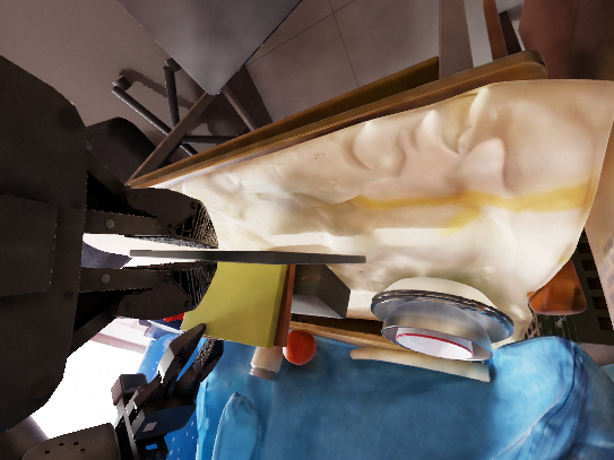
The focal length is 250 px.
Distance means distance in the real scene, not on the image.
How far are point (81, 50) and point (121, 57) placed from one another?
178 mm

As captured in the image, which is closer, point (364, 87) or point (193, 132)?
point (364, 87)

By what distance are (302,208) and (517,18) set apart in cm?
82.0

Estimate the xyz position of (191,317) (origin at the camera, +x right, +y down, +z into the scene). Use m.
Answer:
(-0.191, 0.150, 0.412)

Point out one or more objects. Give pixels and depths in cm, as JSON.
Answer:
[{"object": "round fruit", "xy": [307, 343], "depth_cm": 48.9}, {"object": "book", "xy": [303, 255], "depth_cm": 15.7}, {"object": "long beige roll", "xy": [397, 355], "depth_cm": 39.8}]

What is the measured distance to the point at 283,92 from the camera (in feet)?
3.151

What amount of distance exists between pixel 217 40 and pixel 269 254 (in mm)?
667

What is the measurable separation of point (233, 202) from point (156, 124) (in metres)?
1.082

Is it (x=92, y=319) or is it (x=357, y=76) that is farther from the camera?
(x=357, y=76)

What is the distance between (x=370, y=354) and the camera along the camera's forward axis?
0.437 m

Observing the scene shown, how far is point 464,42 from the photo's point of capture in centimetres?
22.4

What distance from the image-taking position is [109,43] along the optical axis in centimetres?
100.3

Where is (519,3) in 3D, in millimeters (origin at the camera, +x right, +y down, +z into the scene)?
(520, -542, 610)

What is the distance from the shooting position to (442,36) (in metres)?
0.249

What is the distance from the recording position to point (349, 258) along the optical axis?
0.690 ft

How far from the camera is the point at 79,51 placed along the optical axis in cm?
106.8

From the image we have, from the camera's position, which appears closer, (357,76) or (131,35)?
(357,76)

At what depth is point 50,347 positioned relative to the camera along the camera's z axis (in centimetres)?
6.1
